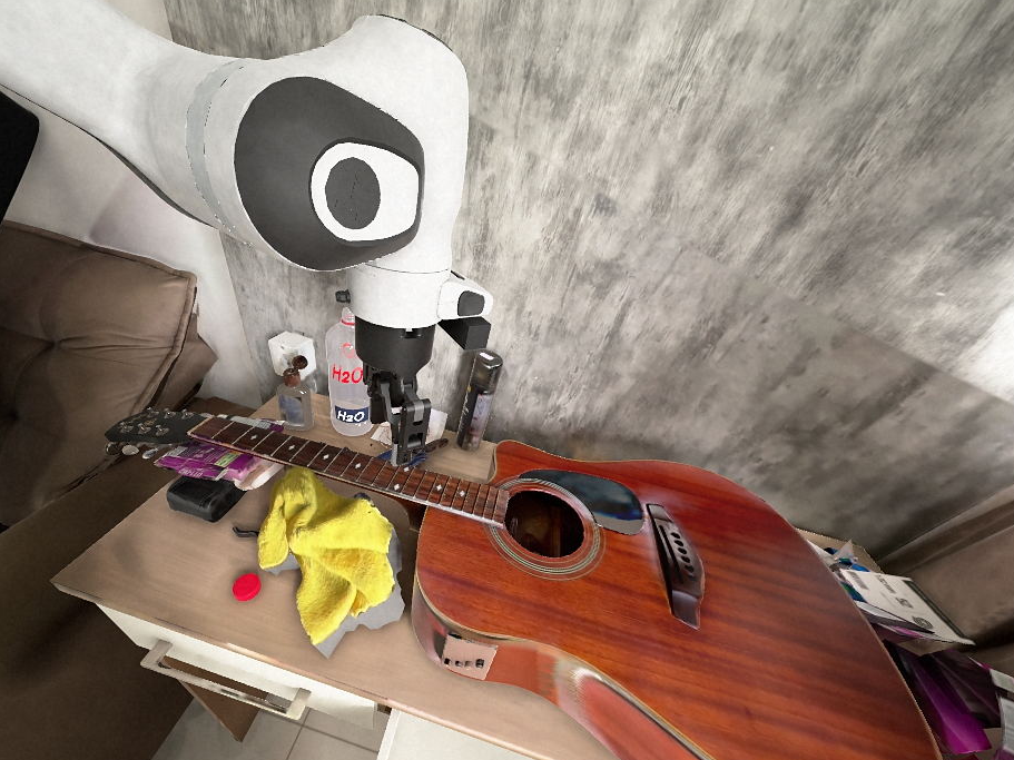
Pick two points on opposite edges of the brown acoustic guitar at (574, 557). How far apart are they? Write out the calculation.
Actual size ≈ 36.0 cm
Endpoints: (496, 683), (636, 459)
Size in pixels = √((636 − 496)² + (683 − 459)²) = 264 px
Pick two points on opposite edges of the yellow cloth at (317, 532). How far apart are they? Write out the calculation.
Actual size ≈ 23.1 cm
Endpoints: (280, 477), (380, 626)
Size in pixels = √((380 − 280)² + (626 − 477)²) = 179 px
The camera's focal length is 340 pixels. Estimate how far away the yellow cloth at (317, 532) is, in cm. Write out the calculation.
Distance from the camera = focal length × actual size ÷ size in pixels = 340 × 23.1 ÷ 179 = 43.9 cm
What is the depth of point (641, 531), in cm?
43.9
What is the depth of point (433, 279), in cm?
27.3
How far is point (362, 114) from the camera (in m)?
0.169
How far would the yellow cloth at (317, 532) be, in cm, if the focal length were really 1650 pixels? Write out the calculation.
Distance from the camera = focal length × actual size ÷ size in pixels = 1650 × 23.1 ÷ 179 = 212.9 cm
